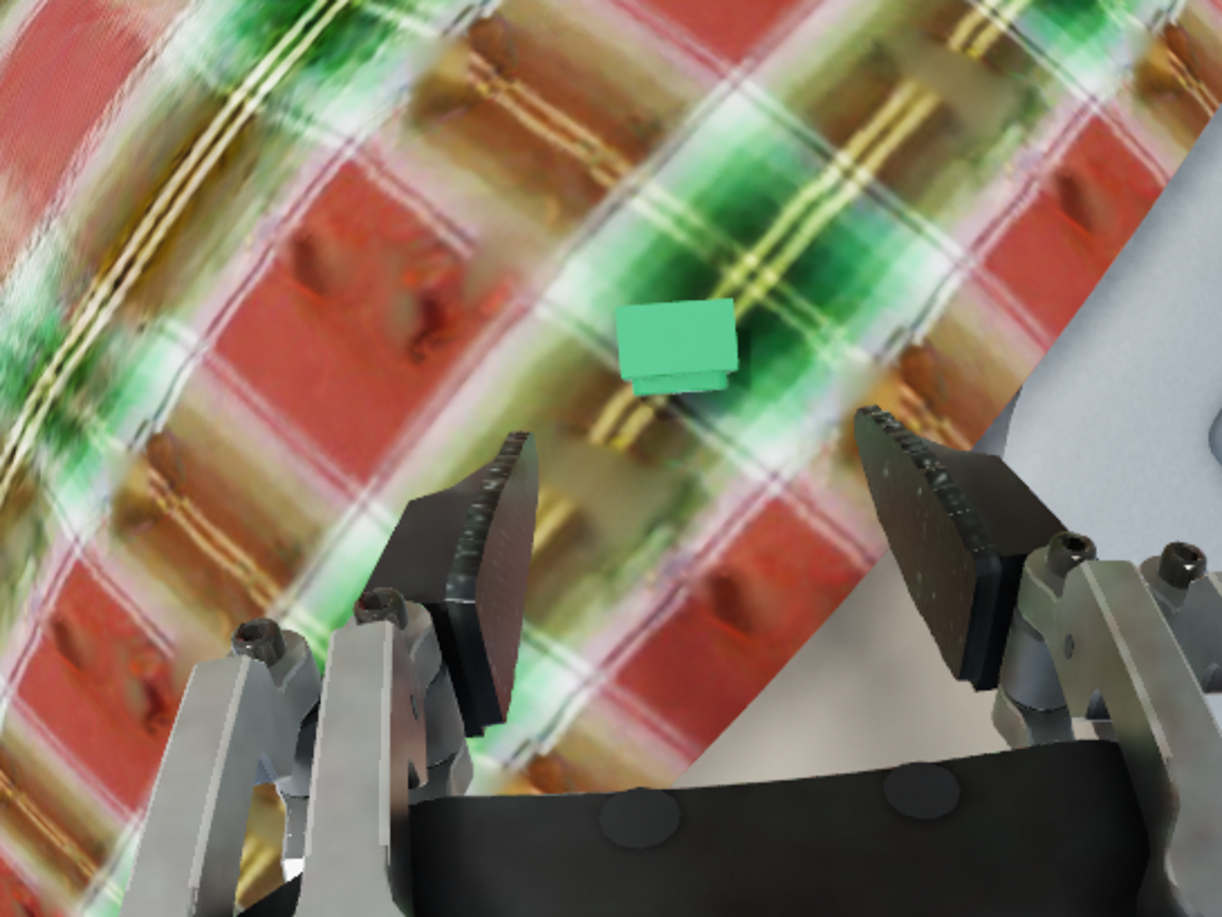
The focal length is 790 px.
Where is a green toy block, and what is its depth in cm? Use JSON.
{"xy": [671, 332], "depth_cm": 18.7}
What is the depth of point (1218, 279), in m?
0.459
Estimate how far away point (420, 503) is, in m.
0.105
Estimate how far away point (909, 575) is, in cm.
10.8
